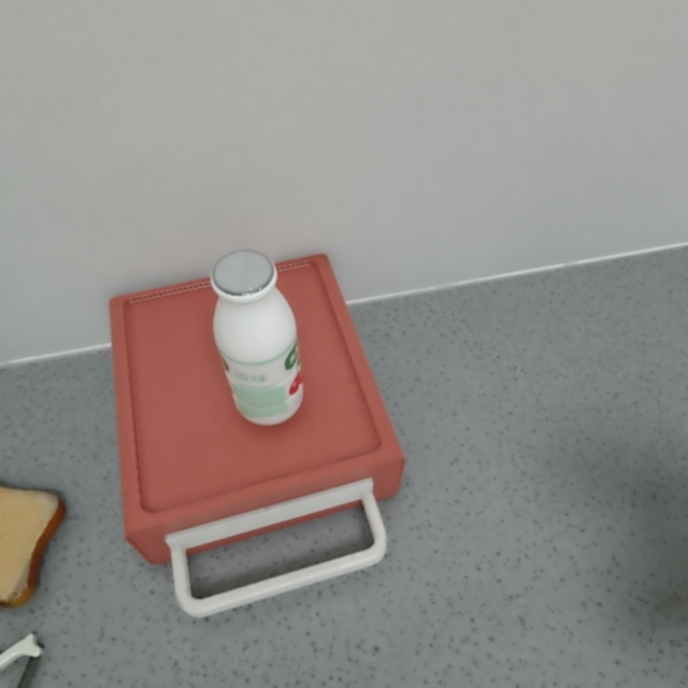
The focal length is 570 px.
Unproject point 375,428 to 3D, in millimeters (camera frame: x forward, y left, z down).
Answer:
(417, -23, 62)

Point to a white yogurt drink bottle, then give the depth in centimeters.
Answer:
(240, 320), 32.6 centimeters

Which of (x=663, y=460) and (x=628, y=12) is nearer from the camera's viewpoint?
(x=628, y=12)

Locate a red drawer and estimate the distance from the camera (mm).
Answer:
(242,472), 398 mm

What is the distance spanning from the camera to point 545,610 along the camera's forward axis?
0.417 metres

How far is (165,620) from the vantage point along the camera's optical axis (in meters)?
0.411

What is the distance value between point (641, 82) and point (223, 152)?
13.00 inches

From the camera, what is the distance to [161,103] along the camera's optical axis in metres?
0.374

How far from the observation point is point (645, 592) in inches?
16.70

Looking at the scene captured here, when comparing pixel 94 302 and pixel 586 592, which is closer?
pixel 586 592

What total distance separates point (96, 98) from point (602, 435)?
1.544ft

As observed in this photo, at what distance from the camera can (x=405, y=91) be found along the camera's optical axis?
408mm

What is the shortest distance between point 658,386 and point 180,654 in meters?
0.462

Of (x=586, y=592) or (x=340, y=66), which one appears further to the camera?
(x=586, y=592)

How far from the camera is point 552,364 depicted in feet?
1.779

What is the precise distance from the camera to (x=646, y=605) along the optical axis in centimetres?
41.9

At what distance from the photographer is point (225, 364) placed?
36.4 centimetres

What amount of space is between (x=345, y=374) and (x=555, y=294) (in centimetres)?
27.5

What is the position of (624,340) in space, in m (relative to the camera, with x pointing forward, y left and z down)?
(0.560, -0.275, -0.004)
